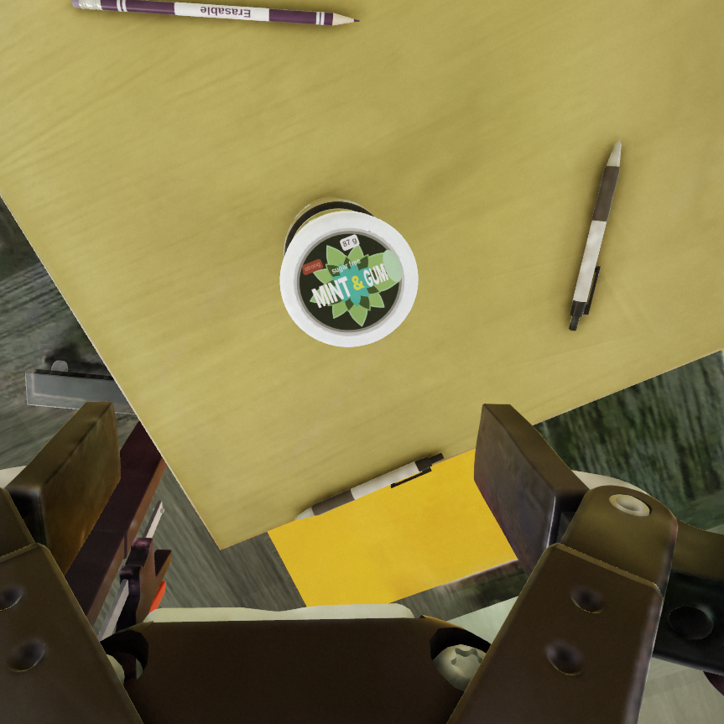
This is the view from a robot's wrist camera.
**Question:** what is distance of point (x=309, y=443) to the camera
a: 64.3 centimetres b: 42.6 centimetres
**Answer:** b

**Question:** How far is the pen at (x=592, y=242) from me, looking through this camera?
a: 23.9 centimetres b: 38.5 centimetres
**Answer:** b

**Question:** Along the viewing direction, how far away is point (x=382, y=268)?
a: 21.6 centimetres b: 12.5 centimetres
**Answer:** a

